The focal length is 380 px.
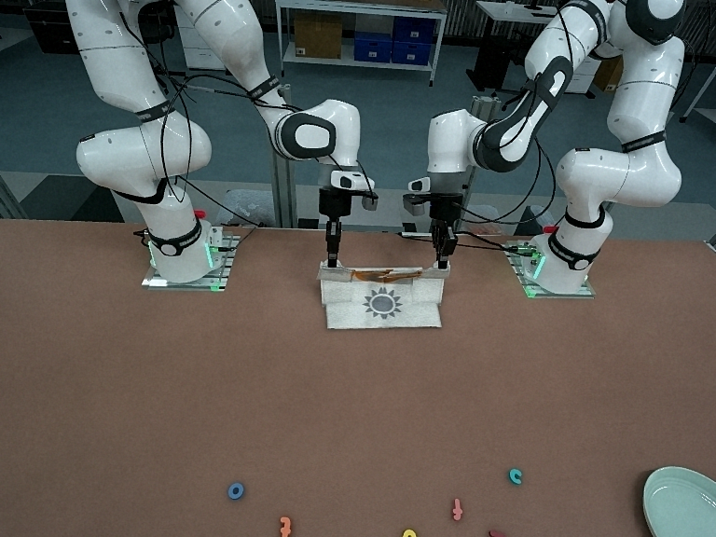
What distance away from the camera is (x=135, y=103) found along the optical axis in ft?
2.382

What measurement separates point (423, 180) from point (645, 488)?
2.425 ft

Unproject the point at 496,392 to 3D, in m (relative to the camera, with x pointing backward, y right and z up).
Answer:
(-0.856, 0.310, -0.279)

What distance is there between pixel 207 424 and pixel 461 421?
51.9 centimetres

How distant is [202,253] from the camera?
3.263 feet

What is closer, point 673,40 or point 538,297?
point 673,40

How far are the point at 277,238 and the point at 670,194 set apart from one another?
39.20 inches

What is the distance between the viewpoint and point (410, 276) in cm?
94.8

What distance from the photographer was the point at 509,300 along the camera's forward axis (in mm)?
1058

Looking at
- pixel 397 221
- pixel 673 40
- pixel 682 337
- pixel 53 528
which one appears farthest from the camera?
pixel 397 221

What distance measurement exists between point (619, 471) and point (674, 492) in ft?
0.315

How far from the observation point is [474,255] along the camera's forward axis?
118.1 cm

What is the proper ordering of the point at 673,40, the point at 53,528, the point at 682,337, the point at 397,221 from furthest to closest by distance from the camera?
the point at 397,221, the point at 682,337, the point at 673,40, the point at 53,528

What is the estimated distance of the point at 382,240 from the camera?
120.2 cm

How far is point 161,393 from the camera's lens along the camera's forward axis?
0.802 m

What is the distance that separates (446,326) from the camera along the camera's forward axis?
0.978 metres

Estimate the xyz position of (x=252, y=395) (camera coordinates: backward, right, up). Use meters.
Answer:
(-0.812, -0.225, -0.270)

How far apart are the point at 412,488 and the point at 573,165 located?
30.17 inches

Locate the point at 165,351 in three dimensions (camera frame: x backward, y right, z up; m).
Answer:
(-0.872, -0.439, -0.190)

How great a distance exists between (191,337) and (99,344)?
201mm

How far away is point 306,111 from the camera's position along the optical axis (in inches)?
30.65

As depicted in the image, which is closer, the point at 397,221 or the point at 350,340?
the point at 350,340

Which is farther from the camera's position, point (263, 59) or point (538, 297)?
point (538, 297)
